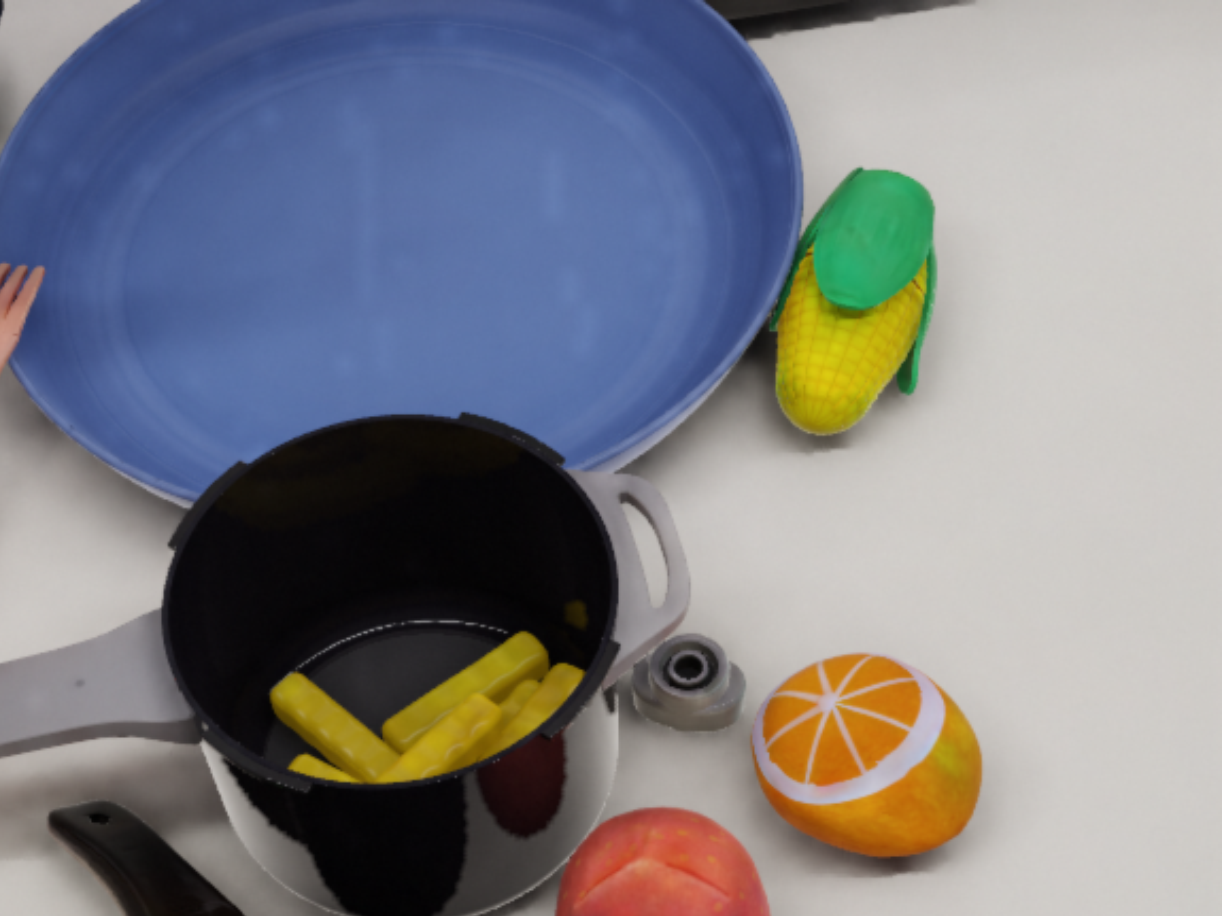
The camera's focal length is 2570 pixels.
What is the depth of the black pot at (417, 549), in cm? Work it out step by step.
Physical span ≈ 11.1 cm
Edges: (233, 824), (369, 416)
Span in pixels = √((369 - 233)² + (824 - 416)²) = 430 px
Depth = focal length × physical span / span in pixels = 2570 × 11.1 / 430 = 66.3 cm
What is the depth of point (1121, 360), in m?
0.759
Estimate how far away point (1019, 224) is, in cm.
79.4
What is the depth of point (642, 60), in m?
0.832
